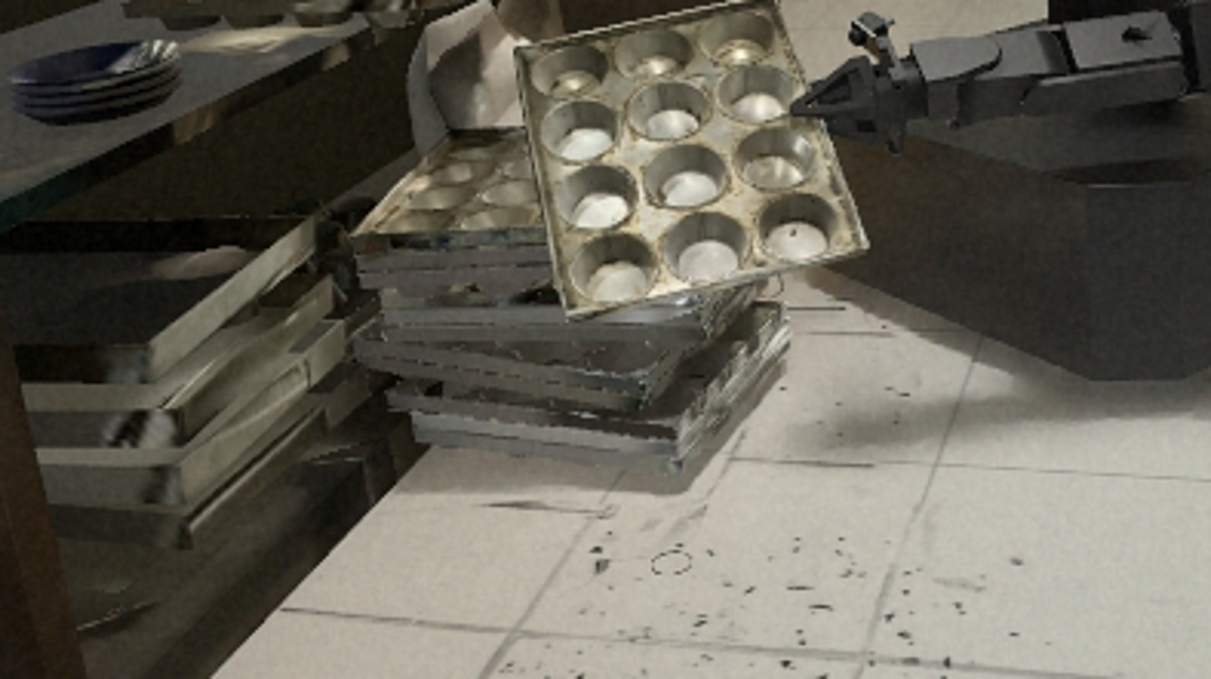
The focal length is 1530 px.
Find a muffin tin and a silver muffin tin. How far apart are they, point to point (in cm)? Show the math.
Muffin tin: at (425, 419), depth ≈ 156.1 cm
Silver muffin tin: at (696, 192), depth ≈ 139.7 cm
Offset in the image plane ≈ 36.9 cm
Depth offset = 156.1 - 139.7 = 16.4 cm
Straight-line distance = √(offset in the image plane² + depth offset²) = √(36.9² + 16.4²) = 40.4 cm
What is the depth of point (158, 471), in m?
1.241
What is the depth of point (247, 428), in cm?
133.5
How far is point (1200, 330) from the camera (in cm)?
152.4
